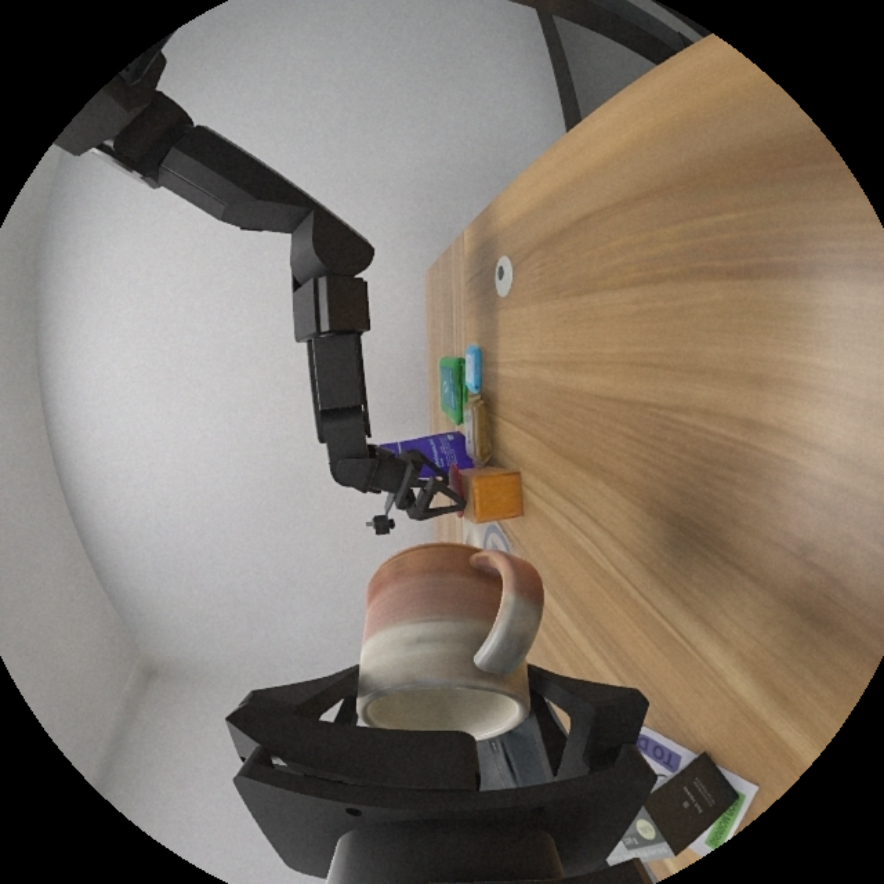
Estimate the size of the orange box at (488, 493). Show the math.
Actual size ≈ 8.6 cm
Edge pixels: (464, 496), (521, 491)
Size in pixels = √((521 − 464)² + (496 − 491)²) = 57 px
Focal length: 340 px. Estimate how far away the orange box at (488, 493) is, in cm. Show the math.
Depth = focal length × actual size ÷ size in pixels = 340 × 8.6 ÷ 57 = 51.3 cm
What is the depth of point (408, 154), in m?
0.941
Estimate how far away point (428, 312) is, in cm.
104.8
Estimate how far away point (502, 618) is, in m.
0.107
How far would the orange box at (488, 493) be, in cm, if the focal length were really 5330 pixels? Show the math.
Depth = focal length × actual size ÷ size in pixels = 5330 × 8.6 ÷ 57 = 804.2 cm
